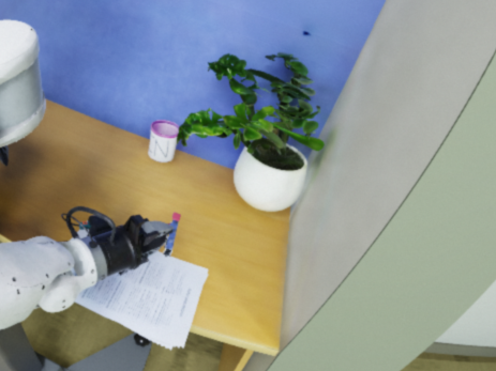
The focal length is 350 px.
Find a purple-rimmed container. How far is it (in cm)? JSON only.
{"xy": [159, 145], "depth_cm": 94.2}
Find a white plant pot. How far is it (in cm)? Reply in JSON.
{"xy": [267, 186], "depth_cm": 85.7}
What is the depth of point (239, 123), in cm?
71.6
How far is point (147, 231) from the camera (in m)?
0.545
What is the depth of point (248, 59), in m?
0.930
